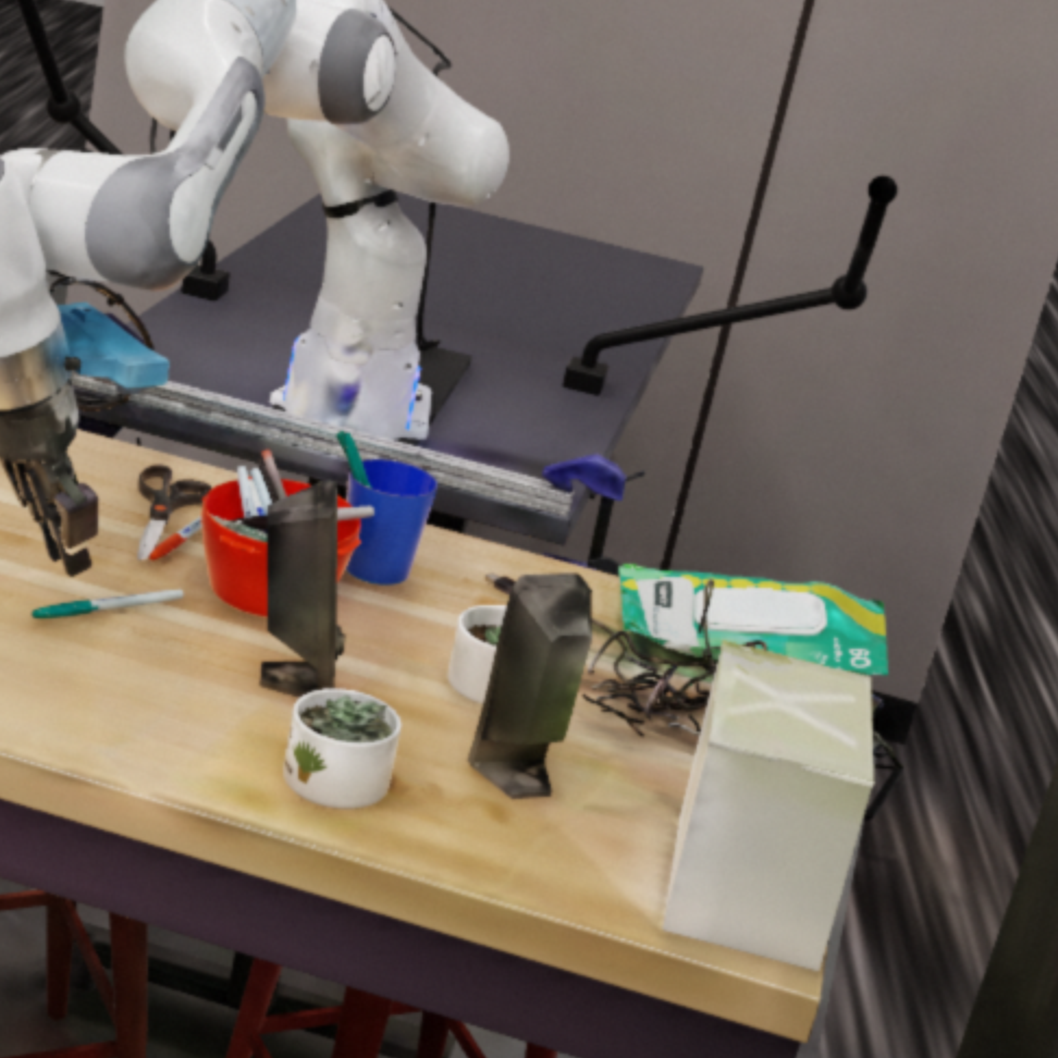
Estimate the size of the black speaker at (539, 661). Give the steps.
Actual size ≈ 18.0 cm
Edges: (505, 794), (562, 572)
Size in pixels = √((562 - 505)² + (794 - 572)²) = 229 px
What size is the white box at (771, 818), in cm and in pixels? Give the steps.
Actual size ≈ 21.6 cm
Edges: (739, 950), (809, 662)
Size in pixels = √((809 - 739)² + (950 - 662)²) = 296 px
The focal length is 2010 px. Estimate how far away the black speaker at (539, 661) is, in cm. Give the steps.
Distance from the camera = focal length × actual size / size in pixels = 2010 × 18.0 / 229 = 158.0 cm
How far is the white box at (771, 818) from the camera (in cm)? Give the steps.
Distance from the camera = focal length × actual size / size in pixels = 2010 × 21.6 / 296 = 146.7 cm
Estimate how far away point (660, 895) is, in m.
1.445
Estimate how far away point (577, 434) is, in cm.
241.3
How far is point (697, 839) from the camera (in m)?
1.375
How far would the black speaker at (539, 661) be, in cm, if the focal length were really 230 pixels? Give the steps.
Distance from the camera = focal length × actual size / size in pixels = 230 × 18.0 / 229 = 18.1 cm
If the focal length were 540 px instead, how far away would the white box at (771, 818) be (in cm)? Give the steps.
Distance from the camera = focal length × actual size / size in pixels = 540 × 21.6 / 296 = 39.4 cm
